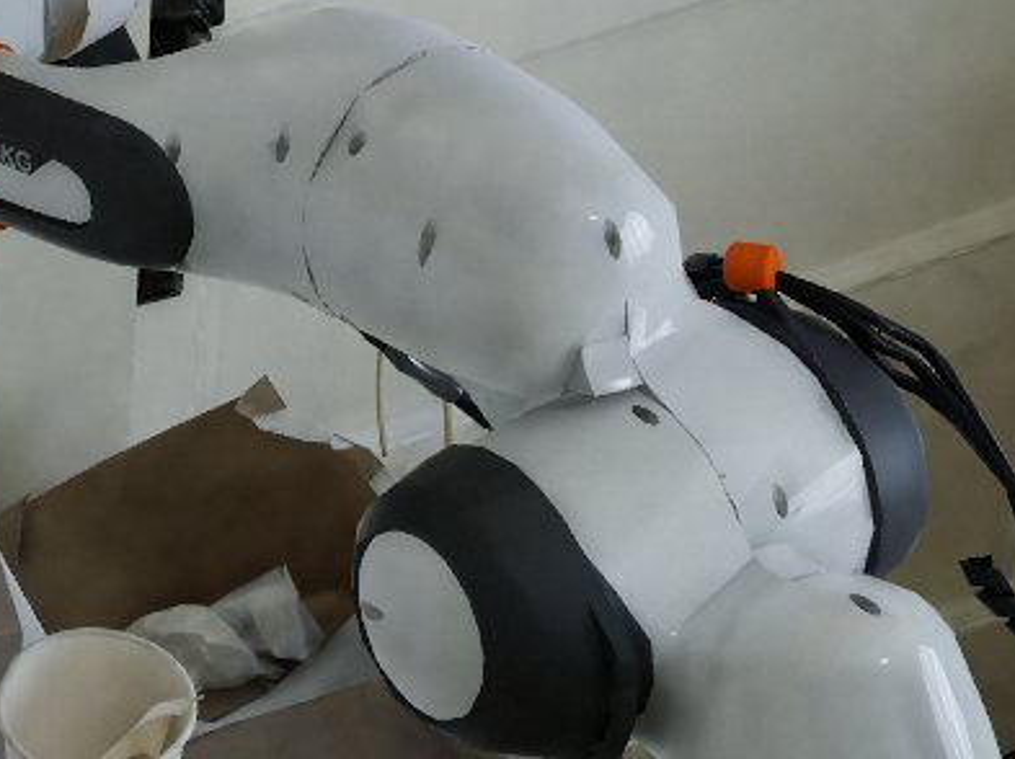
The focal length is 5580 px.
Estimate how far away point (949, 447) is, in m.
3.606
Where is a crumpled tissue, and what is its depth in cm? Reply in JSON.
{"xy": [264, 600], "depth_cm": 284.9}
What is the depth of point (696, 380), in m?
1.934
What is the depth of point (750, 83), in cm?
328.2
